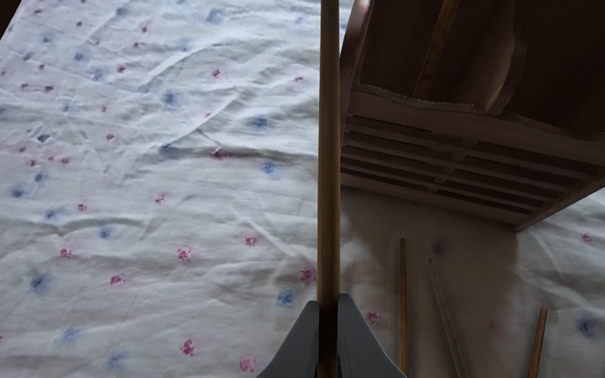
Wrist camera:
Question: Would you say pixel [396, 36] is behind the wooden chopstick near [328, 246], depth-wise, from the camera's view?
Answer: Yes

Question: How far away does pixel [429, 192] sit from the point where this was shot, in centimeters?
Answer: 25.8 centimeters

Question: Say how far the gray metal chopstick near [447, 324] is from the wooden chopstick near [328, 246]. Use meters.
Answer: 0.182 meters

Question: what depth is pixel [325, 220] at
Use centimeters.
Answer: 9.6 centimeters

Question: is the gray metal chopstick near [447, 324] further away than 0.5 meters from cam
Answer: No

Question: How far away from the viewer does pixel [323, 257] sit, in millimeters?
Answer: 99 millimeters

